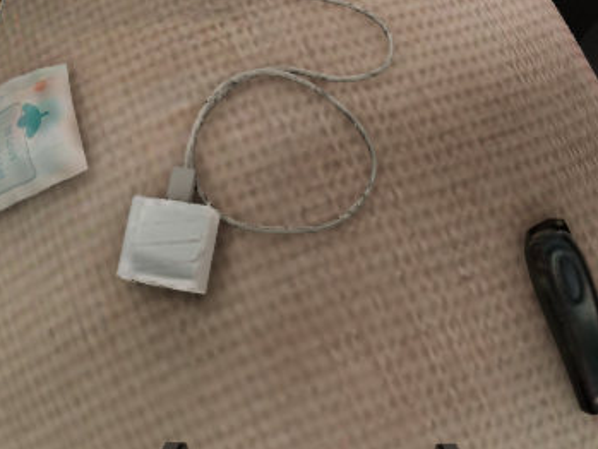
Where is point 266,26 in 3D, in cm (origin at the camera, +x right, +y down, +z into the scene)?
(-2.4, -14.0, 36.9)

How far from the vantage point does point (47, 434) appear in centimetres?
31.3

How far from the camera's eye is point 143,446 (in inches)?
12.26

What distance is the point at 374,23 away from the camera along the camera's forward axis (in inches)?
14.49

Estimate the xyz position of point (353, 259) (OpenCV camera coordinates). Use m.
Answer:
(0.034, 0.021, 0.333)

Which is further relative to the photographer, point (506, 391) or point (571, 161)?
point (571, 161)

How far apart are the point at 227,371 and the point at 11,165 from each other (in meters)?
0.200

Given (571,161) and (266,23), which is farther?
(266,23)

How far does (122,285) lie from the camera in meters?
0.333

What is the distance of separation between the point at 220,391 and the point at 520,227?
21.7 cm

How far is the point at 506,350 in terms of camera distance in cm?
31.9

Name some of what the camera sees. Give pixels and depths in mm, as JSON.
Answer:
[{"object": "black hair clipper", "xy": [556, 261], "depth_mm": 302}, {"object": "cable plug", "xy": [182, 194], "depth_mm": 327}, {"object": "white cable", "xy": [280, 69], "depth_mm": 358}, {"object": "white charger block", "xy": [185, 233], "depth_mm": 311}]

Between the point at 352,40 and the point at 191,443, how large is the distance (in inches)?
11.26

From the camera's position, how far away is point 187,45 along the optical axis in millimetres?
367

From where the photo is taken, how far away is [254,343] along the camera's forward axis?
12.74 inches

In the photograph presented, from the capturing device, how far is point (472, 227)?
336 millimetres

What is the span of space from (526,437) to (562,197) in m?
0.161
